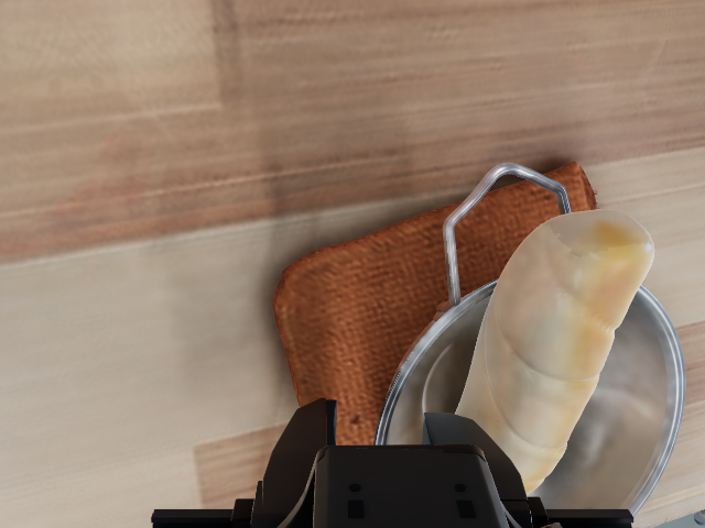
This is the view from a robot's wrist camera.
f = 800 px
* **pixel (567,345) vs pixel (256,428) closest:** Pixel (567,345).
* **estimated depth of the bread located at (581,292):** 17.2 cm.
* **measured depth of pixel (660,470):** 23.0 cm.
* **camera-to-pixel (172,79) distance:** 18.8 cm.
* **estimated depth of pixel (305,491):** 13.2 cm.
